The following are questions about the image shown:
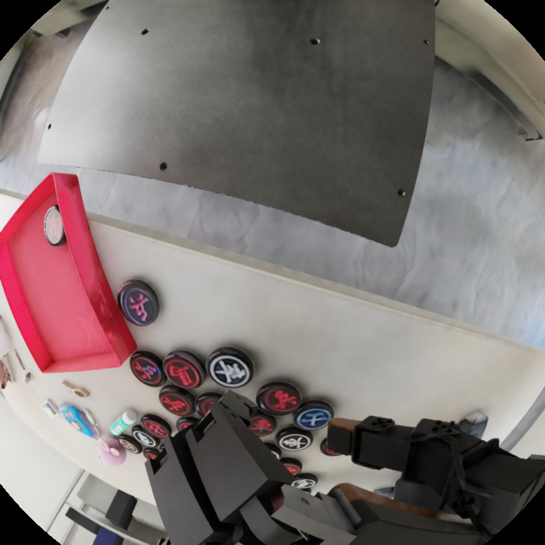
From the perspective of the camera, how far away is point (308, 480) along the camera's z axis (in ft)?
0.817

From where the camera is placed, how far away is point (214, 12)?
0.534 ft

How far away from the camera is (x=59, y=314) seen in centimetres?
20.6

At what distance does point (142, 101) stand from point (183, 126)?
73mm

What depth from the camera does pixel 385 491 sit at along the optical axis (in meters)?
0.273

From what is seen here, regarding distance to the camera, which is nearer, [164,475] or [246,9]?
[164,475]

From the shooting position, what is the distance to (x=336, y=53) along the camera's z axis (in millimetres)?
179

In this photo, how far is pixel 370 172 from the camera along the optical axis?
0.215 meters

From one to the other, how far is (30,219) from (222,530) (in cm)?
34.3

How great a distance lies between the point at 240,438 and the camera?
0.243ft

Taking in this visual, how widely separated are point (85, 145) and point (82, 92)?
3.79 inches

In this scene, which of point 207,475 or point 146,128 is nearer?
point 207,475

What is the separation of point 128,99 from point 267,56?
17.3 centimetres

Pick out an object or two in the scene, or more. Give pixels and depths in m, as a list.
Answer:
- red plastic tray [53,296]: 0.200 m

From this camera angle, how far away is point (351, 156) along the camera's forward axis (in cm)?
21.2

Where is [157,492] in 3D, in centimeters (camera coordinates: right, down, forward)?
(-5.1, 9.7, 6.3)

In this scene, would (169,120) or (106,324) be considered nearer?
(106,324)

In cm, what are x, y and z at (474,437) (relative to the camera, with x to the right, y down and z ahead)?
(11.6, 9.5, 7.7)
